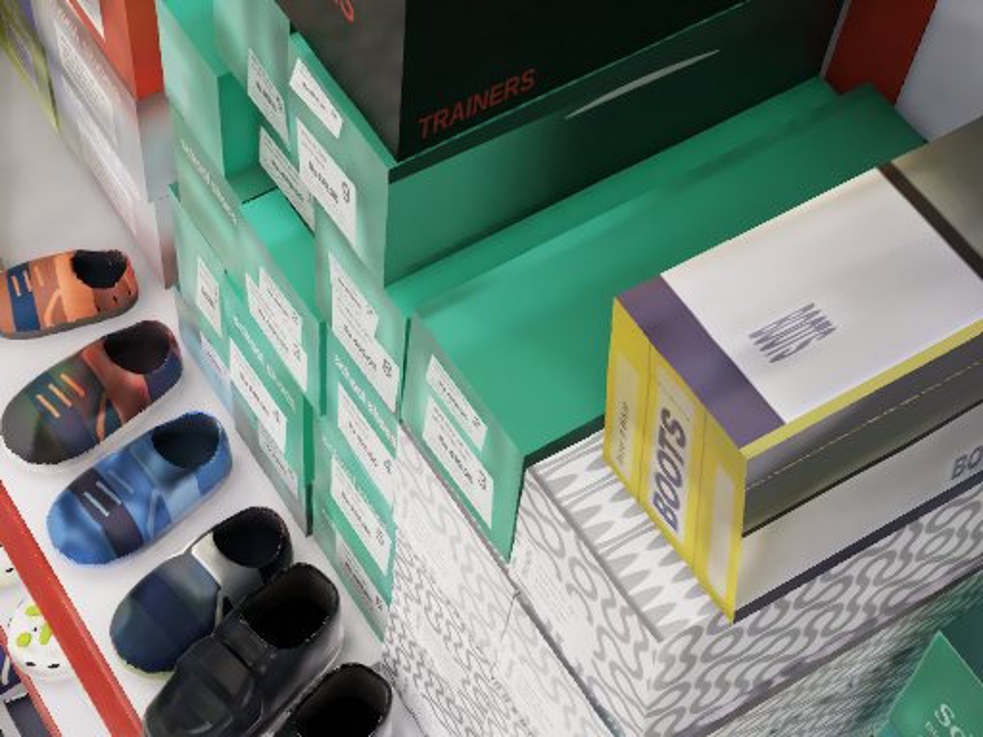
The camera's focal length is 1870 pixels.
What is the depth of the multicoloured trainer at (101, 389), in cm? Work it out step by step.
Actual size ~ 15.3 cm
Opposite edges: (9, 456), (175, 337)
Apparent size = sqrt((175 - 9)**2 + (456 - 337)**2) = 204 px
Depth = focal length * actual size / apparent size = 1870 * 15.3 / 204 = 140.2 cm
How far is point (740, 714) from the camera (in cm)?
100.2
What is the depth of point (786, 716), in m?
1.095
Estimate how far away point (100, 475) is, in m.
1.381
